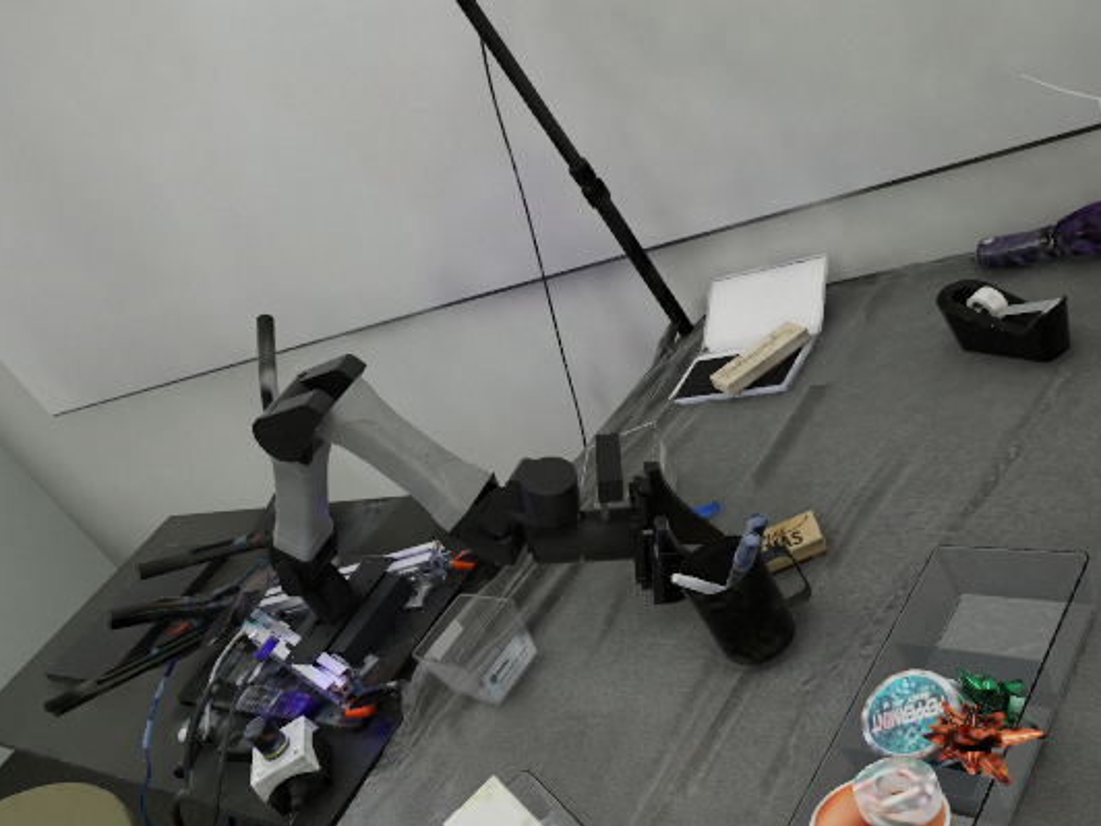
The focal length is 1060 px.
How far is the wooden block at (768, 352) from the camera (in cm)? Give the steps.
Real span ≈ 13.9 cm
Edges: (720, 388), (804, 327)
Span in pixels = √((804 - 720)² + (388 - 327)²) = 104 px
Depth = focal length × real span / span in pixels = 1060 × 13.9 / 104 = 141.7 cm
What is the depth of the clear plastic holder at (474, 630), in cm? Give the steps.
Real span ≈ 12.1 cm
Edges: (443, 613), (521, 675)
Span in pixels = √((521 - 443)² + (675 - 613)²) = 100 px
Depth = focal length × real span / span in pixels = 1060 × 12.1 / 100 = 128.3 cm
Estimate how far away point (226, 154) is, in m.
2.013
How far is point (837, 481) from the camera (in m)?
1.182
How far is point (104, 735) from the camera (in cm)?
167.7
